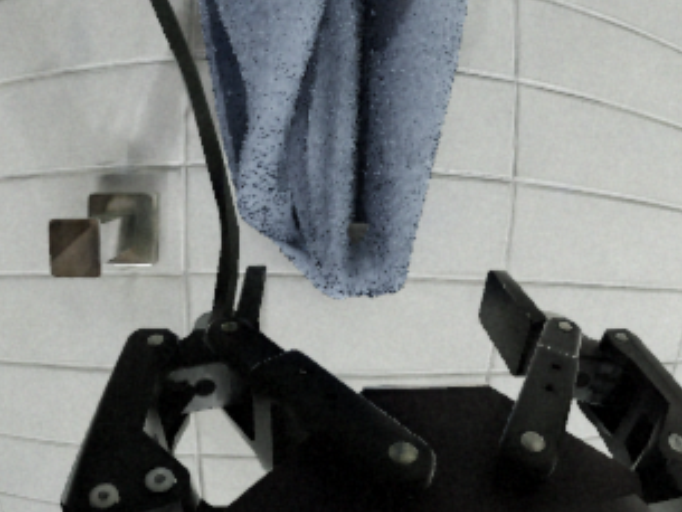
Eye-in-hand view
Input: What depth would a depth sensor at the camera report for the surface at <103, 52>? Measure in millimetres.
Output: 265 mm
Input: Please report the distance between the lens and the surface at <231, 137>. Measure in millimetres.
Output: 258 mm
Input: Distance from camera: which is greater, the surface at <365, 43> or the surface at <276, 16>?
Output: the surface at <365, 43>
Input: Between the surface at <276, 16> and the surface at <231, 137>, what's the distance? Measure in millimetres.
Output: 98 mm
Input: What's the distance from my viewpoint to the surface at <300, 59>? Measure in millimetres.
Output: 186 mm
